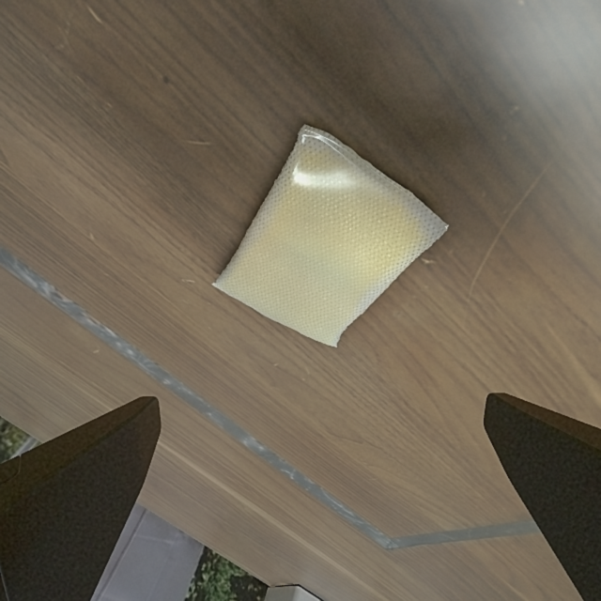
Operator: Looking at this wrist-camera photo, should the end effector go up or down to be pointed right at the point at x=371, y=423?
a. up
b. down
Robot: b.
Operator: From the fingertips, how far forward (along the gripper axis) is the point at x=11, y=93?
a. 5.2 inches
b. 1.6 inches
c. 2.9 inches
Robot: a.
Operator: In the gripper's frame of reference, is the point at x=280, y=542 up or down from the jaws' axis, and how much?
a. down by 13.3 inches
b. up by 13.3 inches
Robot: a.
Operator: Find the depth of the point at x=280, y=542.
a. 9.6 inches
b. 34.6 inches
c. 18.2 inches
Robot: c.
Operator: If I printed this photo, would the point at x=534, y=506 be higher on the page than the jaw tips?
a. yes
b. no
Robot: b.
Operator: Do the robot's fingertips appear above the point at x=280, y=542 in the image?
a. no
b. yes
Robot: b.
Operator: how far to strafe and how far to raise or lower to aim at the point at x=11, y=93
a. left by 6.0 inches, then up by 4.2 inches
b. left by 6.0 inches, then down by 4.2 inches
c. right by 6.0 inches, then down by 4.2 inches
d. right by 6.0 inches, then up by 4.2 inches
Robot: a.
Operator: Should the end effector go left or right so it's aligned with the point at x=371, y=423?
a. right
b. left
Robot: a.
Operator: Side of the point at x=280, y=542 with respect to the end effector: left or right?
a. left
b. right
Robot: a.
